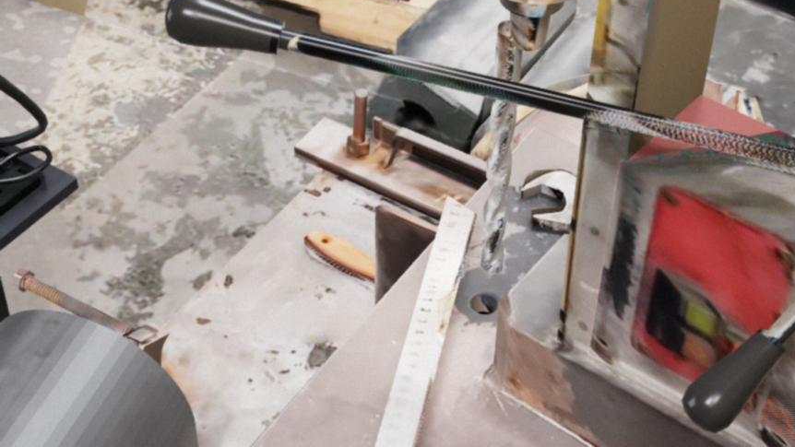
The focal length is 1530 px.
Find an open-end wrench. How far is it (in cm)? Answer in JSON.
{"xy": [563, 178], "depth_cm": 115.9}
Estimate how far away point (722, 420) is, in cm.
77.0
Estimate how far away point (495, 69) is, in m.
0.928
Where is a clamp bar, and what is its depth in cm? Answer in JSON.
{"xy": [433, 183], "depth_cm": 139.2}
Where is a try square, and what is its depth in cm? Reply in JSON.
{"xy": [444, 294], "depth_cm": 105.0}
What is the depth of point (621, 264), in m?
0.888
